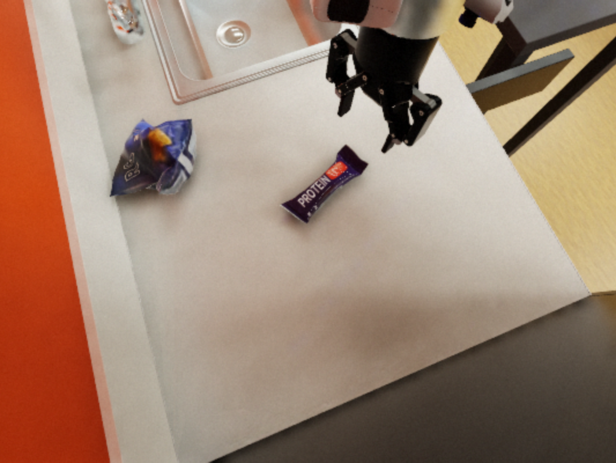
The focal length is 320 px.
How far off is the spot at pixel x=603, y=88 from the purple snack bar at x=316, y=191 in metres? Tell me briefly.
=> About 1.898 m apart.
How far off is the spot at pixel x=392, y=283 from the blue snack bag at x=168, y=152 in metres? Tell me briefly.
=> About 0.365 m apart.
How far off is the spot at pixel x=553, y=122 from the spot at pixel x=544, y=0 in metres? Tell me briefly.
=> About 1.192 m apart.
How far off is the spot at pixel x=13, y=56 from the spot at pixel x=576, y=461 in metres? Tell me briefly.
=> About 0.660 m apart.
